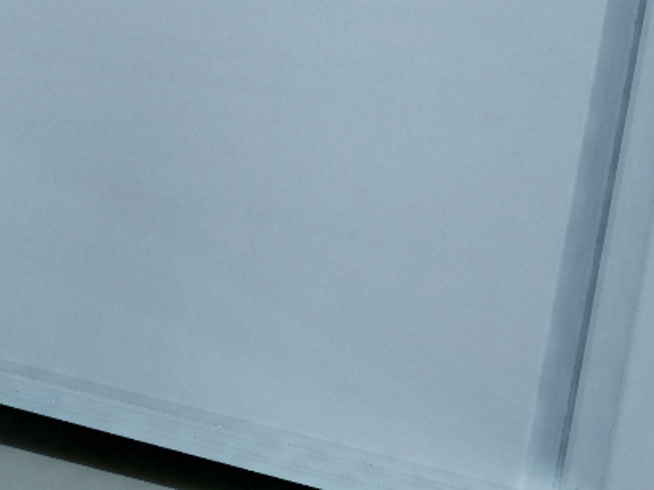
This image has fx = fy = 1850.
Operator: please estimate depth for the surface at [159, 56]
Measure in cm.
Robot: Roughly 29.0 cm from the viewpoint.
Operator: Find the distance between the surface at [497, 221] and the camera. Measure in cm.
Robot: The surface at [497, 221] sits about 26.1 cm away.
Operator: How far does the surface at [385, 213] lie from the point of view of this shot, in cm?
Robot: I'd say 26.9 cm.
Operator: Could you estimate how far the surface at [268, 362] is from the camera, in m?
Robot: The depth is 0.277 m.
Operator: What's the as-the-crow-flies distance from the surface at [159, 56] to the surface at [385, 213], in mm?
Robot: 48 mm
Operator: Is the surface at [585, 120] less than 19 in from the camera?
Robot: yep
